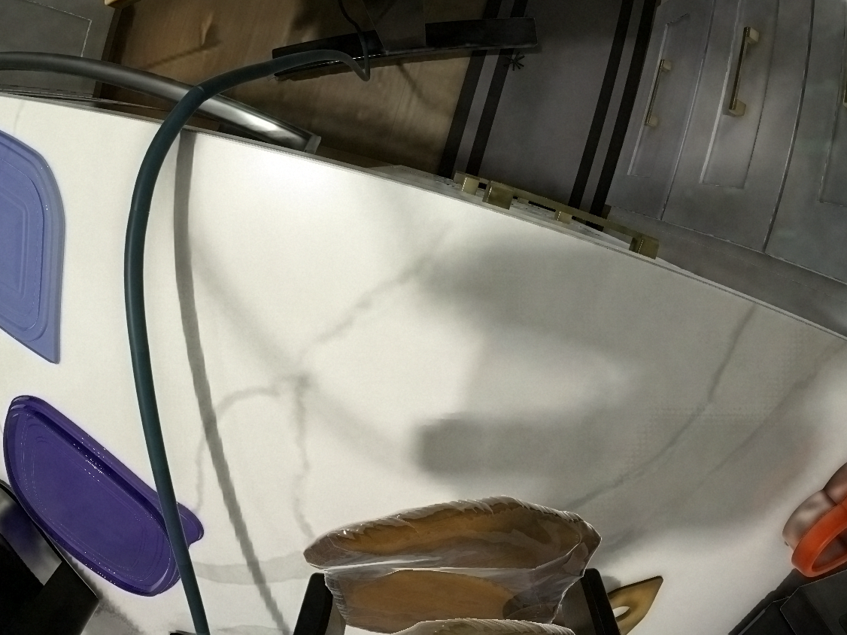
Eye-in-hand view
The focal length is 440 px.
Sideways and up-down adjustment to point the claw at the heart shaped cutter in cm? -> Go 27.1 centimetres right and 13.1 centimetres down.
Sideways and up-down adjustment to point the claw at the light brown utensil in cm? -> Go 13.5 centimetres right and 17.8 centimetres down.
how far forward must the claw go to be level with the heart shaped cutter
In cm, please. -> Approx. 5.7 centimetres.
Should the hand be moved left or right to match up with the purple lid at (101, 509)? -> My answer: left.
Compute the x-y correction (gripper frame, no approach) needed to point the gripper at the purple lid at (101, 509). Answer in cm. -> Go 23.9 centimetres left and 10.3 centimetres down.
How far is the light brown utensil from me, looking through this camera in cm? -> 23.3 centimetres, roughly.
